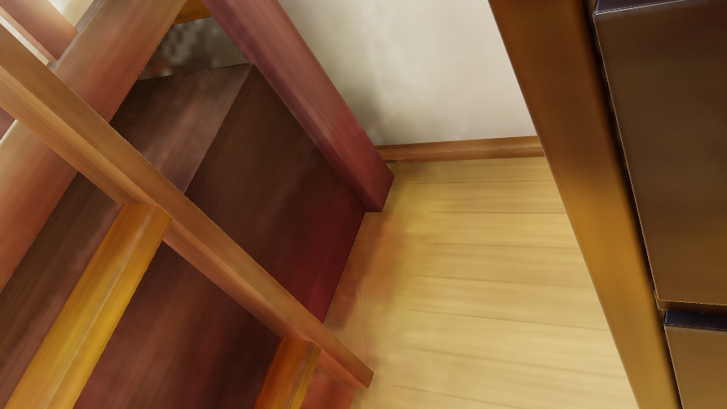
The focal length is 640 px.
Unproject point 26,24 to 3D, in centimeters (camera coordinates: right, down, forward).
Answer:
(-29.6, -15.8, 55.1)

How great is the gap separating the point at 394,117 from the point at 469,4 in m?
0.270

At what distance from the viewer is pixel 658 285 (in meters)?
0.214

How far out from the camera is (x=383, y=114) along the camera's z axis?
3.450 feet

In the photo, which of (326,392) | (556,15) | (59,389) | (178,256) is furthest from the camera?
(326,392)

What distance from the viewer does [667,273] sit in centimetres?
20.7

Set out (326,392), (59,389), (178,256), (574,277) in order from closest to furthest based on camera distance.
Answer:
(59,389), (178,256), (574,277), (326,392)

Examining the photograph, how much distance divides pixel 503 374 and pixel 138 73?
55.9 centimetres

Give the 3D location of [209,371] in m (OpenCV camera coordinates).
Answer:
(-0.191, 0.205, 0.773)

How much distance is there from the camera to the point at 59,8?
2.005ft

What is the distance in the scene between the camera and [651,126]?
6.11 inches

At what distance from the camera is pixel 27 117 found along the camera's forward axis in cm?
50.4

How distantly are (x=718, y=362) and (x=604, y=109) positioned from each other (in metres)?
0.142

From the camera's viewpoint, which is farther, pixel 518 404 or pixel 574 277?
pixel 574 277

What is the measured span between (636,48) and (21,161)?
1.771 ft

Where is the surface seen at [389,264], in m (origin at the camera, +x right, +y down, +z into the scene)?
(0.040, 0.093, 0.991)

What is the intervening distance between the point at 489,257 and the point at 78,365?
0.587m

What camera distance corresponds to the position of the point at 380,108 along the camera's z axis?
41.01 inches

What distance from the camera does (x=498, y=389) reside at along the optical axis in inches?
31.47

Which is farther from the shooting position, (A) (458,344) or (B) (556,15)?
(A) (458,344)

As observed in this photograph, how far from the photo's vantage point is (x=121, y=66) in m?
0.632

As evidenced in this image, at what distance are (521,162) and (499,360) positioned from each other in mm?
322

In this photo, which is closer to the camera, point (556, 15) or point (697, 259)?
point (556, 15)
